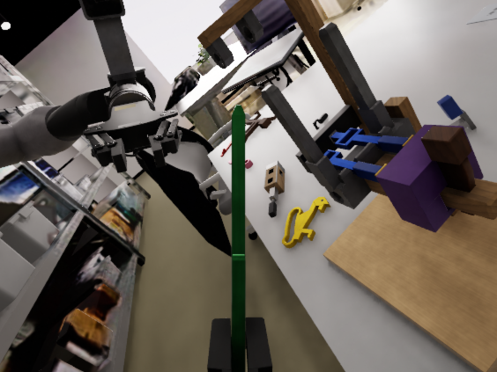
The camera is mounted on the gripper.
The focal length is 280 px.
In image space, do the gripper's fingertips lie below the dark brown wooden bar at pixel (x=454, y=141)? Yes
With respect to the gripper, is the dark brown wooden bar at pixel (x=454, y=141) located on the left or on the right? Right
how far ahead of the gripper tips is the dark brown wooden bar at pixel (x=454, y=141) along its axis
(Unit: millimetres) 56 millimetres
